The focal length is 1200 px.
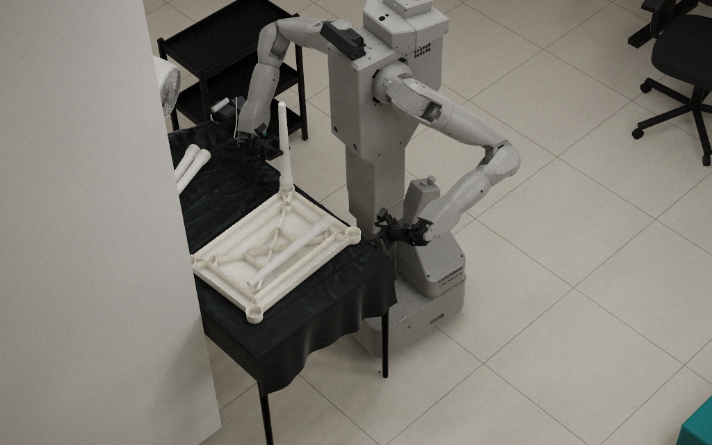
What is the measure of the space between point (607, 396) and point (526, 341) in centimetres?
42.4

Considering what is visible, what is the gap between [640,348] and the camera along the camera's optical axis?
5.14m

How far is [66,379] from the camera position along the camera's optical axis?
4020 mm

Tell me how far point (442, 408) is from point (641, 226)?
1.41 m

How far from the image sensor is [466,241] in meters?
5.58

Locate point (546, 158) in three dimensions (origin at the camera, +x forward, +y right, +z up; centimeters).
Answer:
(595.0, 94.8, 32.0)

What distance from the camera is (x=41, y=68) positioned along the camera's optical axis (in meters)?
3.23

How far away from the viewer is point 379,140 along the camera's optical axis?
172.88 inches

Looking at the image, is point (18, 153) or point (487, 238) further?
point (487, 238)

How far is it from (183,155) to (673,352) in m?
2.23

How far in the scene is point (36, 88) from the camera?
3.25 metres

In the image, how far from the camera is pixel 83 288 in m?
3.83

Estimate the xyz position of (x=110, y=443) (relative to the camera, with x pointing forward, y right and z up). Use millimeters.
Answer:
(4408, -902, -815)

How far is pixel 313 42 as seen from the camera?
4.44 meters

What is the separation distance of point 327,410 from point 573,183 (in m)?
1.75

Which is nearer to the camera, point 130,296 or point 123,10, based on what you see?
point 123,10

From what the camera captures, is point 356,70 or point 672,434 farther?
point 672,434
